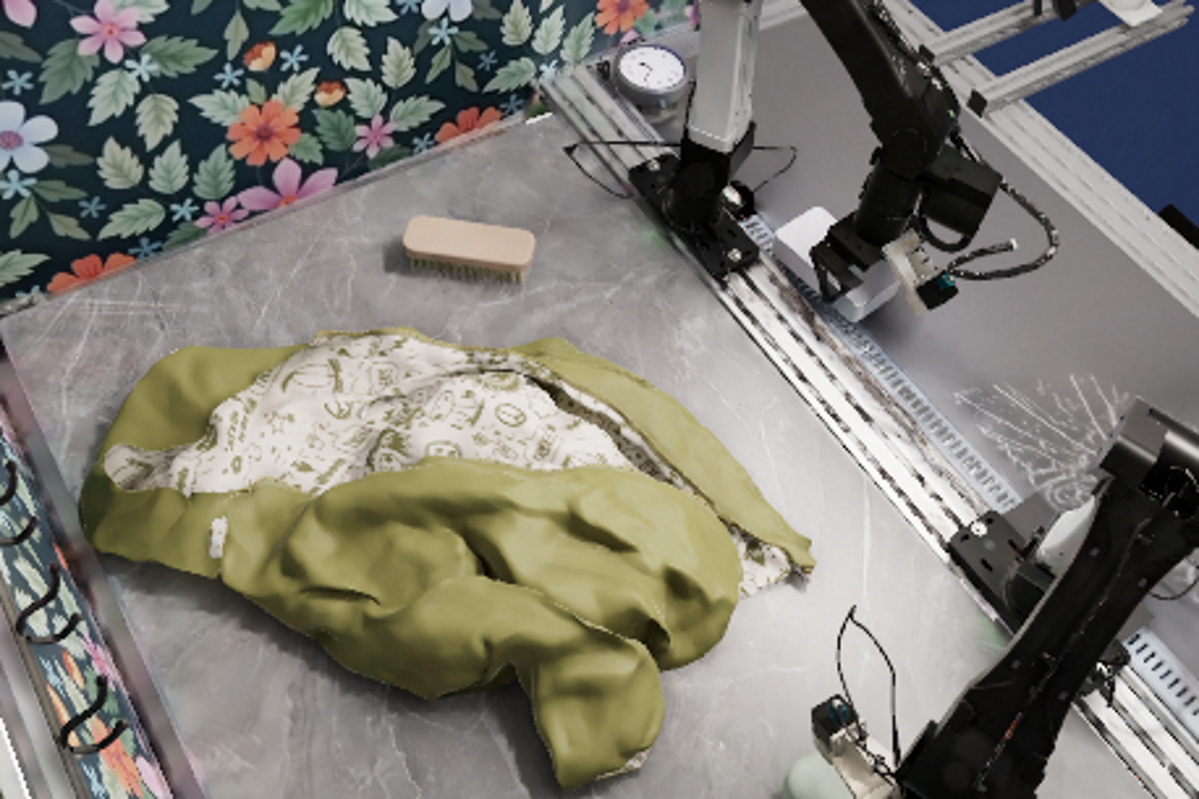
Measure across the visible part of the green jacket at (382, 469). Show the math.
Actual size: about 63.9 cm
Endpoints: (162, 357), (719, 642)
Size in the image = sqrt((719 - 162)^2 + (642 - 357)^2) = 626 px
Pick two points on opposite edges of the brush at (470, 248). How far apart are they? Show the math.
Actual size: about 15.1 cm
Endpoints: (403, 239), (533, 258)
Size in the image = sqrt((533 - 403)^2 + (258 - 239)^2) = 131 px
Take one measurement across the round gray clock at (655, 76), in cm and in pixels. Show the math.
Actual size: about 10.3 cm
Endpoints: (615, 59), (685, 89)
Size in the image = sqrt((685 - 615)^2 + (89 - 59)^2) = 76 px
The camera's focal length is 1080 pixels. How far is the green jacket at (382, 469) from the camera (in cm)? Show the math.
Distance = focal length * actual size / size in the image = 1080 * 63.9 / 626 = 110.2 cm
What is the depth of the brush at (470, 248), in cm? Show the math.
Distance = focal length * actual size / size in the image = 1080 * 15.1 / 131 = 124.5 cm
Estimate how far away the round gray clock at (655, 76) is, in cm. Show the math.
Distance = focal length * actual size / size in the image = 1080 * 10.3 / 76 = 146.4 cm
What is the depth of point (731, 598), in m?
1.03
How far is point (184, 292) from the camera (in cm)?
121.9
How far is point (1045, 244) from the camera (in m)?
1.40
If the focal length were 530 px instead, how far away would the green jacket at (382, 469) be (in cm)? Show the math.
Distance = focal length * actual size / size in the image = 530 * 63.9 / 626 = 54.1 cm
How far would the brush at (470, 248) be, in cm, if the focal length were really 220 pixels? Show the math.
Distance = focal length * actual size / size in the image = 220 * 15.1 / 131 = 25.4 cm
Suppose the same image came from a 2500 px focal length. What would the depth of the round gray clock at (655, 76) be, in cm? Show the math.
Distance = focal length * actual size / size in the image = 2500 * 10.3 / 76 = 338.8 cm
